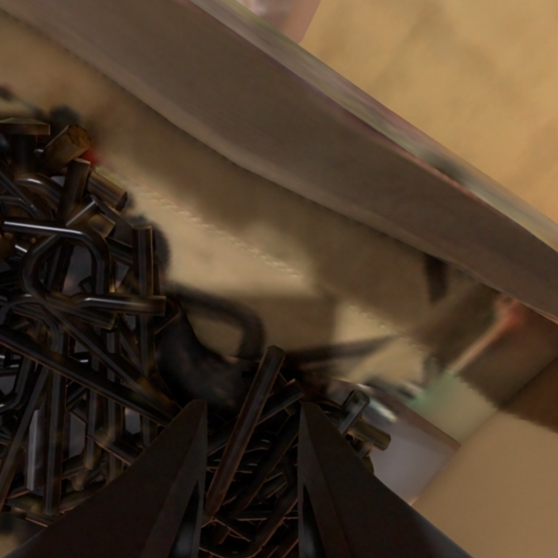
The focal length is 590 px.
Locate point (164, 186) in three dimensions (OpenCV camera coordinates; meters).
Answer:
(-0.025, -0.020, 0.127)

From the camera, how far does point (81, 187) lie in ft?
0.397

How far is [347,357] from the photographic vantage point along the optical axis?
143 millimetres

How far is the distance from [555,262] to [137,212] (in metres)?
0.091

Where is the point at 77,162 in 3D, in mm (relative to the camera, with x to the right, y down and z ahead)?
(-40, -23, 118)

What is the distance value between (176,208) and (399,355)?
0.063m

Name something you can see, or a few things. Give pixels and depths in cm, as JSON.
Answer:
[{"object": "dark metal rod", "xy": [268, 372], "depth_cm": 12.8}]

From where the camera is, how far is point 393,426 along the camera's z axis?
0.148m

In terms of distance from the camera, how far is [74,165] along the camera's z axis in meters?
0.119

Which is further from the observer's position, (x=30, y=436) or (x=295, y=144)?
(x=30, y=436)

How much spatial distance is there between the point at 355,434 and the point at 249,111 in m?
0.093

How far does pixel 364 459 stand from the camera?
0.476 feet

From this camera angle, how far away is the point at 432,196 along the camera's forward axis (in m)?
0.069

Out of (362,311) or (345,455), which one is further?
(362,311)

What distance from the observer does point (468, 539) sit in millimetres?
134

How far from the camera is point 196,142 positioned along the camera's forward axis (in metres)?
0.123

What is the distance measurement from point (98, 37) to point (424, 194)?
50 mm
